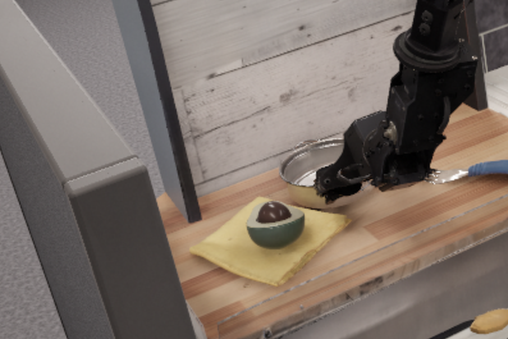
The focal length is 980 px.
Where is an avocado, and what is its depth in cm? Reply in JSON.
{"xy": [275, 220], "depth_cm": 84.9}
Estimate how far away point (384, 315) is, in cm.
85.7
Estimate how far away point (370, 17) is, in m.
1.035
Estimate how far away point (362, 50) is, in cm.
104.3
